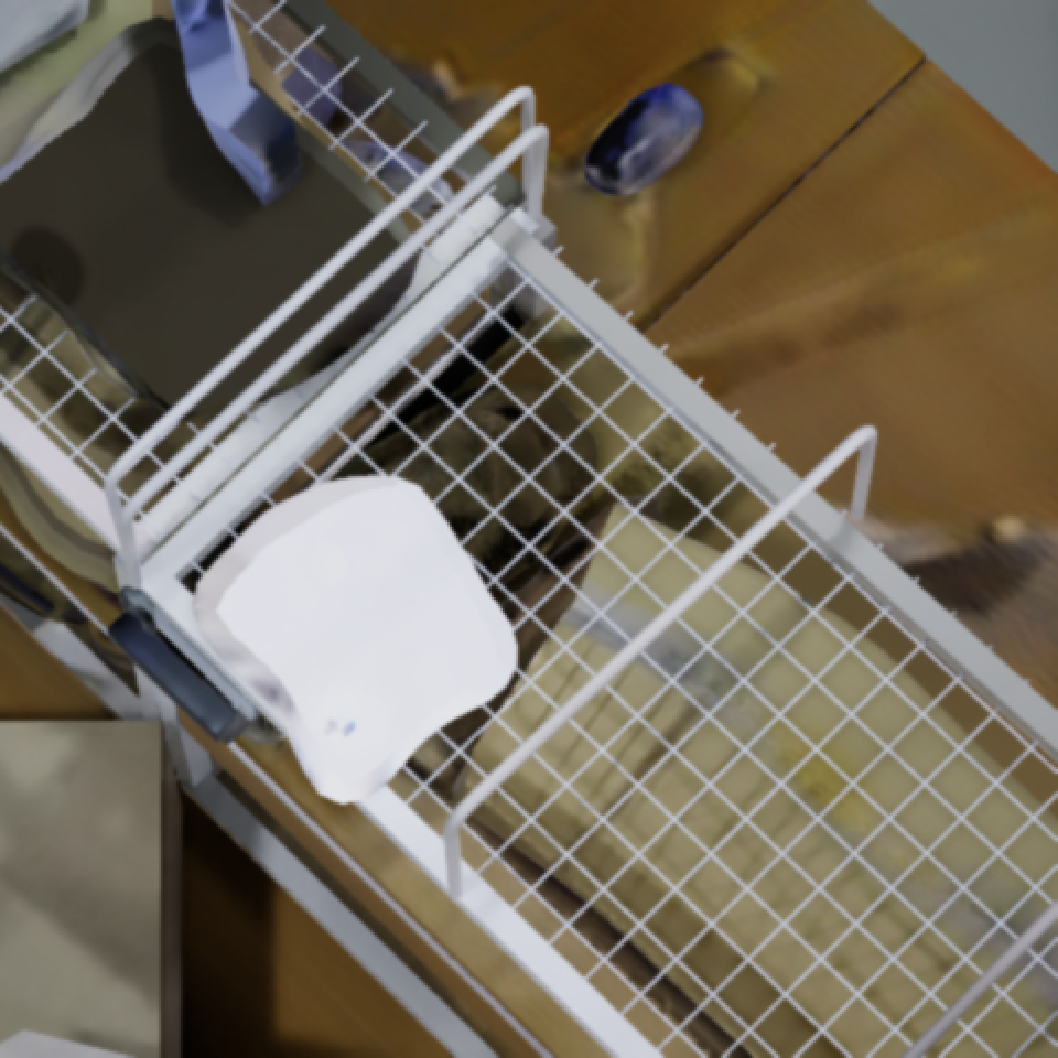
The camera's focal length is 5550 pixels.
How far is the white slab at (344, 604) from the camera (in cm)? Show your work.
Real size ≈ 22.3 cm
Edge pixels: (272, 506), (436, 729)
Size in pixels = √((436 - 272)² + (729 - 506)²) = 277 px
Depth = focal length × real size / size in pixels = 5550 × 22.3 / 277 = 446.8 cm
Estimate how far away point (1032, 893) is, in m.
4.320
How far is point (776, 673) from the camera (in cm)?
438.2
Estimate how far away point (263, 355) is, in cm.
441.5
